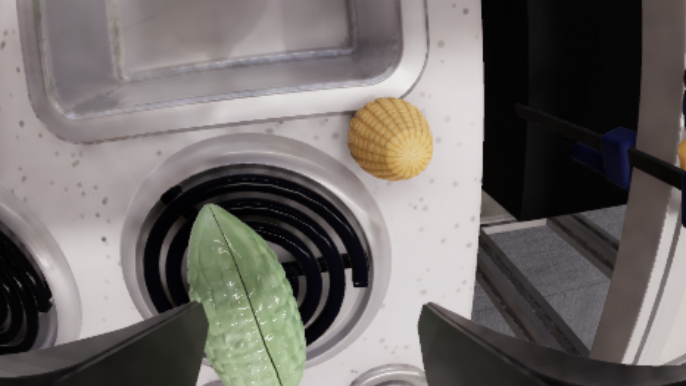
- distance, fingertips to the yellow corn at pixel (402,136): 7.1 centimetres
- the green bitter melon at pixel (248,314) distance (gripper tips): 3.9 centimetres
